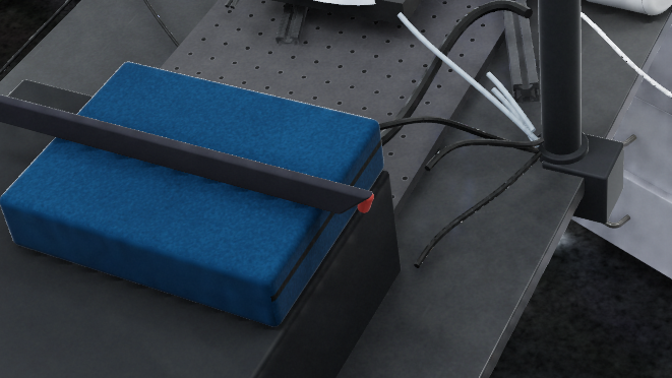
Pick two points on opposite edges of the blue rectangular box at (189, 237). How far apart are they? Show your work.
Real span ≈ 23.9 cm
Edge pixels: (2, 195), (318, 267)
Span in pixels = √((318 − 2)² + (267 − 195)²) = 324 px
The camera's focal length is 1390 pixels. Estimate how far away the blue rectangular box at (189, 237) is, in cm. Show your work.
Depth = focal length × real span ÷ span in pixels = 1390 × 23.9 ÷ 324 = 102.5 cm
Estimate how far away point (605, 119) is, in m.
1.230
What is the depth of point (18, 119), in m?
1.066
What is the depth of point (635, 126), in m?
1.835
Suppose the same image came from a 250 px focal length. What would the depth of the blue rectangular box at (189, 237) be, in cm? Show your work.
Depth = focal length × real span ÷ span in pixels = 250 × 23.9 ÷ 324 = 18.4 cm
